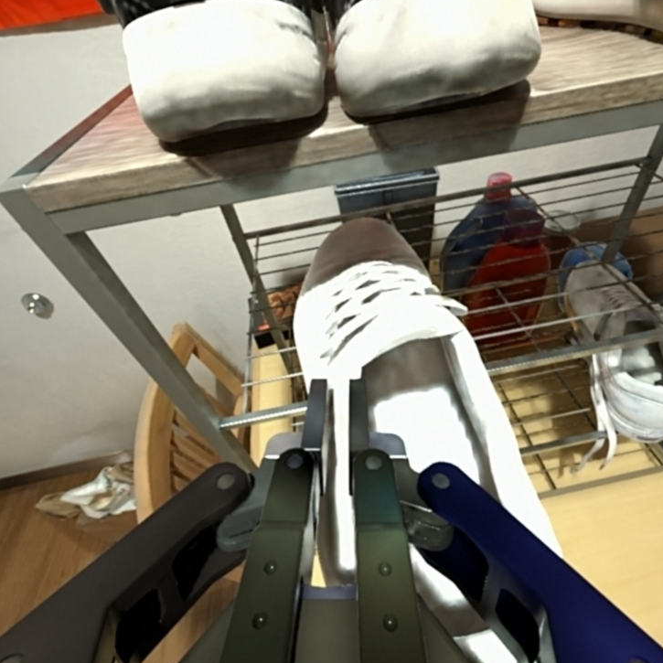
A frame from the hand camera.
[request] If you measured straight from the spot at pixel <534, 562> to the spot at pixel <54, 95> with a ruler, what would you get? Give it in millimetres.
[reply] 929 millimetres
[request] Estimate the distance from the camera to the spot at pixel <144, 376>. Give it in millimetres.
[reply] 1280 millimetres
[request] Would the spot at pixel <534, 562> be more than 180 millimetres from the camera in this shot?
[reply] nope
[request] Estimate depth: the metal shoe rack seen at <53, 199>. Give it in millimetres.
[reply] 153 millimetres
[request] From this vantage point, how far off is the spot at pixel <363, 344>? Give it in millimetres.
[reply] 154 millimetres
[request] Along the viewing direction, how far away is the spot at pixel <457, 70>? Give it in millimetres.
[reply] 106 millimetres
